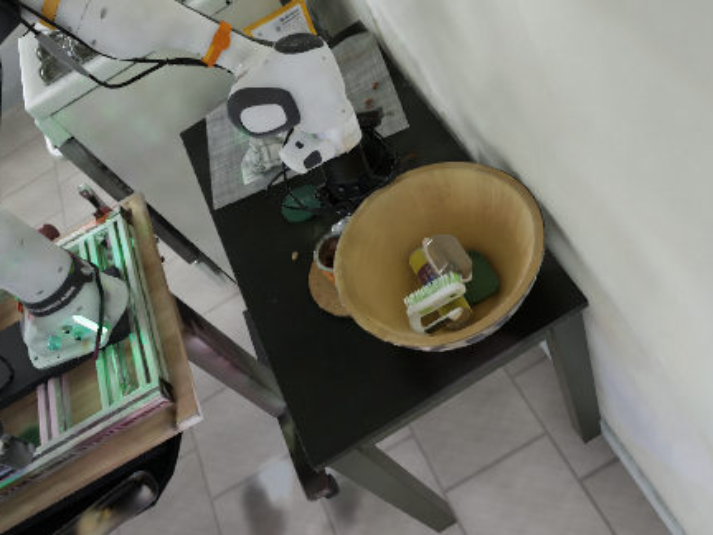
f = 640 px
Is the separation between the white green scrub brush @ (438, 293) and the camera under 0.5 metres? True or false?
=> False.
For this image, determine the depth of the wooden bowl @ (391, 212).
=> From where the picture was taken, the wooden bowl @ (391, 212) is about 1.04 metres away.
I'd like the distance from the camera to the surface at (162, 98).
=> From the viewpoint of this photo, the surface at (162, 98) is 1.59 metres away.
